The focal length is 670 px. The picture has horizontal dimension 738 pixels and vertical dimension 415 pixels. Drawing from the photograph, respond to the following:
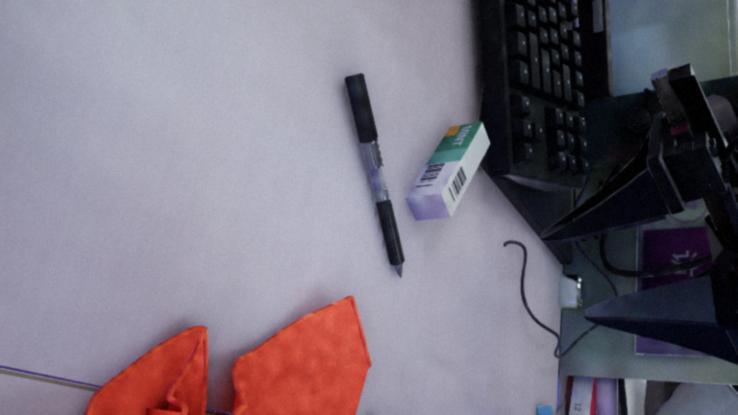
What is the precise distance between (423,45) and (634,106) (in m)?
0.301

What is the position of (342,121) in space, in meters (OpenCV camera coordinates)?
(-0.016, -0.051, 0.393)

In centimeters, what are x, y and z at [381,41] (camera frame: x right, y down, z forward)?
(0.8, -10.8, 43.6)

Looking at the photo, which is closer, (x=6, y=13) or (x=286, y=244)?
(x=6, y=13)

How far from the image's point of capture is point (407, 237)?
443mm

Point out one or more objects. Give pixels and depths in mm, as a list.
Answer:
- black pen (370, 147): 399 mm
- black keyboard (514, 44): 530 mm

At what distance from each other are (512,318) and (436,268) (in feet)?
0.453

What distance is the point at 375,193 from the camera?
40.8 cm

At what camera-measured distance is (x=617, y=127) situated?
0.678m

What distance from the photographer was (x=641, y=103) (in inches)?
26.51

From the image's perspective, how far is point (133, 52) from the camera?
0.275m

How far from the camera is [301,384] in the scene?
0.327 m

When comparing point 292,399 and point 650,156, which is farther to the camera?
point 292,399

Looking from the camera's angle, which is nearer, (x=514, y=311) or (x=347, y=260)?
(x=347, y=260)

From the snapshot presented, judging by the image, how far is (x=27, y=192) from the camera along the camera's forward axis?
0.768ft

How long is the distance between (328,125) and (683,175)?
0.615 ft

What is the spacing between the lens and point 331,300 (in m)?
0.370

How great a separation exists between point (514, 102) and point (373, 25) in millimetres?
152
